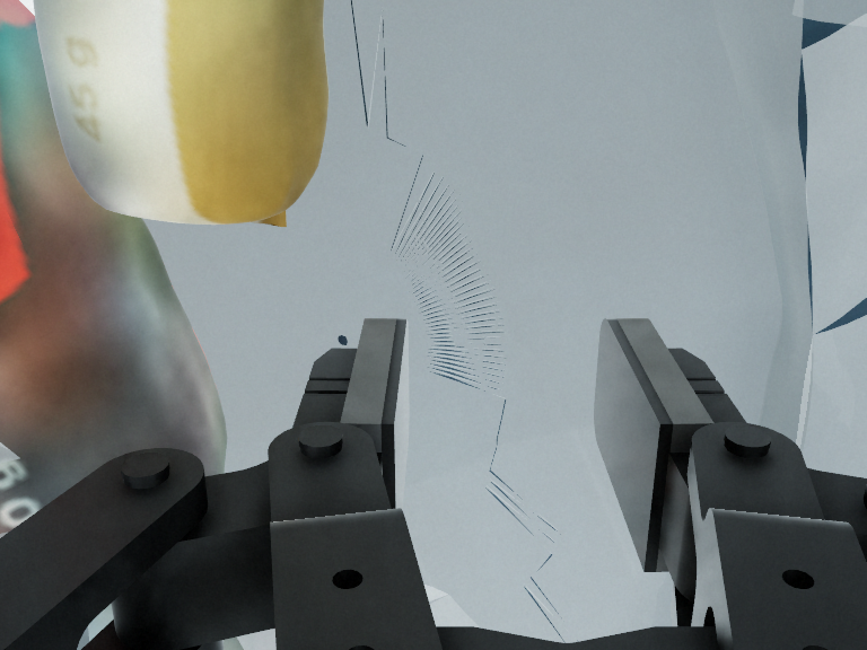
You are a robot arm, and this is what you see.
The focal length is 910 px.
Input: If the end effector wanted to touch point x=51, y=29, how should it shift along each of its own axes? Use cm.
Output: left by 6.5, then up by 5.3, then forward by 0.6
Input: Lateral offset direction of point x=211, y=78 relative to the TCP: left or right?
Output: left
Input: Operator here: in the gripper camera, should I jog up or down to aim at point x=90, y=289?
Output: up
